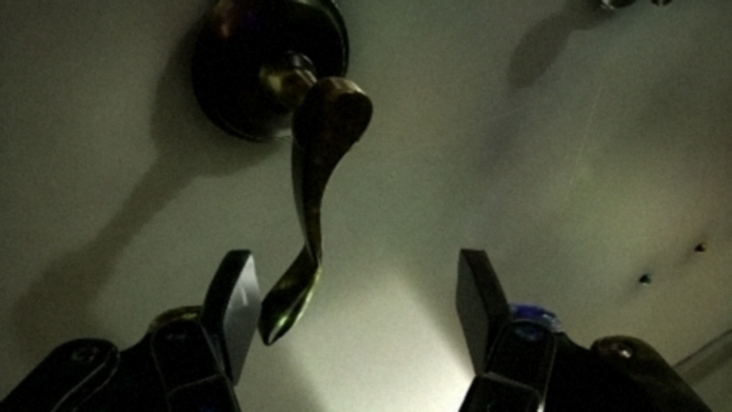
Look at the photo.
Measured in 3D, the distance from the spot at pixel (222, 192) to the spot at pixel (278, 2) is 9.2 centimeters.
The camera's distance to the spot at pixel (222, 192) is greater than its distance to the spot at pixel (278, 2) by 5.4 centimeters.
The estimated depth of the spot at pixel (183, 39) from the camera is 19.3 centimeters.
